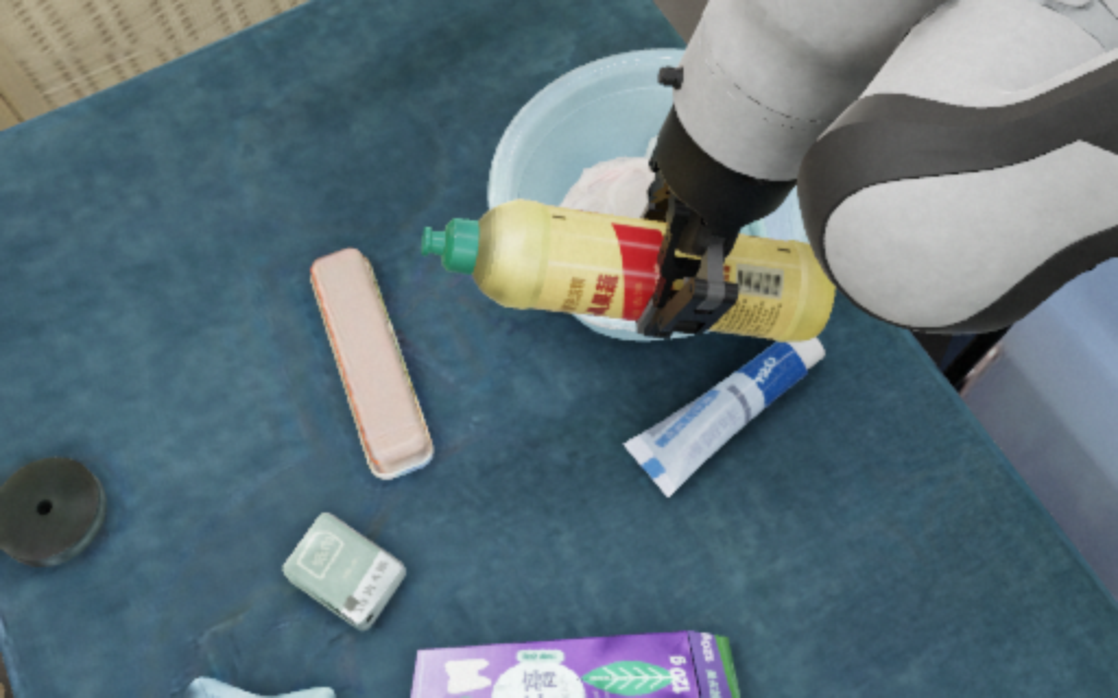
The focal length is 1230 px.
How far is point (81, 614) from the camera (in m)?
0.887
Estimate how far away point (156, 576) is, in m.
0.896
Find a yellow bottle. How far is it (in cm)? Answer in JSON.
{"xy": [557, 269], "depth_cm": 69.2}
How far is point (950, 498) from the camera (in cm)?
87.5
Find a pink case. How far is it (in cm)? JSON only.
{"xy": [339, 280], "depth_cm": 97.6}
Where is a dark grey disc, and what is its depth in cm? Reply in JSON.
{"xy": [84, 507], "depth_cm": 90.9}
